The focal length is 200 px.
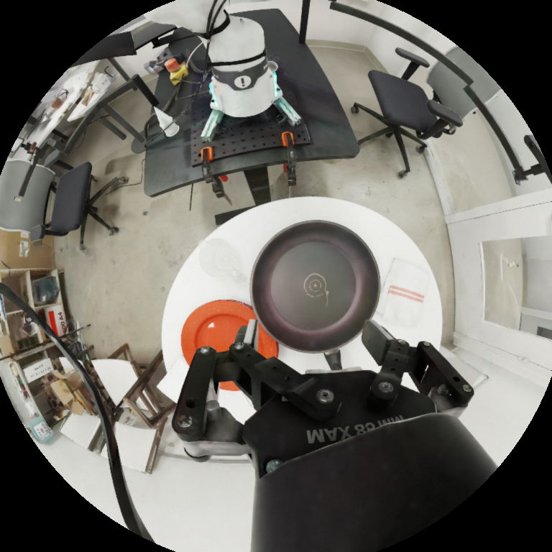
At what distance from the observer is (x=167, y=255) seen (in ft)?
4.044

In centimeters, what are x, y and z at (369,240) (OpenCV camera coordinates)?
(24.9, -9.5, 49.8)

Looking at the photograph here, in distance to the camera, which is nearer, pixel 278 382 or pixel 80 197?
pixel 278 382

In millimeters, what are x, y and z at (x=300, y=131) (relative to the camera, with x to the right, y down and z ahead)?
(61, -366, 422)

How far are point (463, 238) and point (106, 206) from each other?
9.436 feet

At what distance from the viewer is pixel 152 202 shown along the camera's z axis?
1214mm

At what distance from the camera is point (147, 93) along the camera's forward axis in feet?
1.170

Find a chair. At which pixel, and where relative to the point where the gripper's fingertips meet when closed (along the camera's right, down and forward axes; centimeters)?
[140,456], offset (-78.4, 96.2, 45.1)

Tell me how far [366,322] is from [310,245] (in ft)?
1.198

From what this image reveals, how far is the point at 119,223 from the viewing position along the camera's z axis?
122.1cm

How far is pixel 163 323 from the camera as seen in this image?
20.17 inches

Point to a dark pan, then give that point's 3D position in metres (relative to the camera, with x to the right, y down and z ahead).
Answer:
(315, 259), at (0.100, -0.040, 0.497)

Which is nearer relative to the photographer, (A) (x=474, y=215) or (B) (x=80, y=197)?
(B) (x=80, y=197)

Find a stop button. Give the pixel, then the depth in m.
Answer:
[177,73], 0.381 m

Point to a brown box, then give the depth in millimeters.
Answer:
[72,376], 754 millimeters

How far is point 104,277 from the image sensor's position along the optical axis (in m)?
1.242

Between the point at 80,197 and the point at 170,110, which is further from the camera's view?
the point at 80,197

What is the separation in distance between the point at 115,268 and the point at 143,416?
1111 mm

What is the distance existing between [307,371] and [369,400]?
3.5 centimetres

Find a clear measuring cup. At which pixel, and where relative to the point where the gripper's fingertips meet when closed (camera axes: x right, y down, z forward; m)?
(222, 259), offset (-0.165, -0.082, 0.335)

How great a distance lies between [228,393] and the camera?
0.521 metres

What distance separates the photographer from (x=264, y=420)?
0.061 meters
